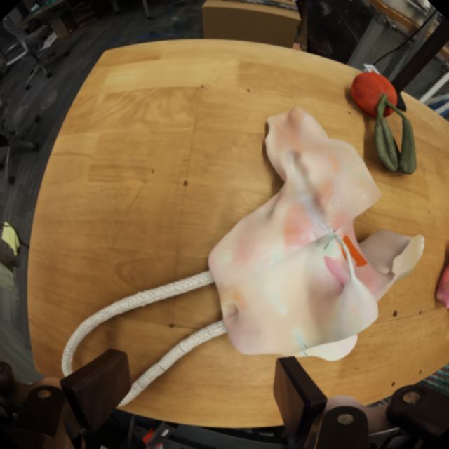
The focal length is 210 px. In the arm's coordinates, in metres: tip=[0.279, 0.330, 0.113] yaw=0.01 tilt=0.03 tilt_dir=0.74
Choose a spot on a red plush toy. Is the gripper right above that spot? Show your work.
Red plush toy: at (377, 103)
Spot straight below the gripper: (211, 308)
Offset right in the picture ≈ 0.239 m
Offset up in the picture ≈ 0.263 m
Picture right, in the arm's axes = (cos(yaw), sin(yaw)) = (cos(0.01), sin(0.01)) = (1.000, 0.010)
Picture up, in the arm's axes = (-sin(yaw), cos(yaw)) = (-0.010, 1.000)
Move = offset right × picture right + offset up × picture up = 0.239 × (1.000, 0.010) + 0.263 × (-0.010, 1.000) = (0.236, 0.265) m
New position = tip + move = (0.279, 0.330) + (0.236, 0.265) = (0.515, 0.595) m
Length of the move = √(0.236² + 0.265²) = 0.355 m
Lined up (within 0.02 m)? 0.355 ≥ 0.02, so no
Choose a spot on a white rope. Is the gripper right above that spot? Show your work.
White rope: at (75, 341)
Spot straight below the gripper: (211, 308)
Offset right in the picture ≈ -0.144 m
Offset up in the picture ≈ -0.045 m
Picture right, in the arm's axes = (cos(yaw), sin(yaw)) = (cos(0.01), sin(0.01)) = (1.000, 0.010)
Picture up, in the arm's axes = (-sin(yaw), cos(yaw)) = (-0.010, 1.000)
Move = offset right × picture right + offset up × picture up = -0.144 × (1.000, 0.010) + (-0.045) × (-0.010, 1.000) = (-0.144, -0.046) m
New position = tip + move = (0.279, 0.330) + (-0.144, -0.046) = (0.135, 0.284) m
Length of the move = √((-0.144)² + (-0.046)²) = 0.151 m
Lined up (within 0.02 m)? 0.151 ≥ 0.02, so no
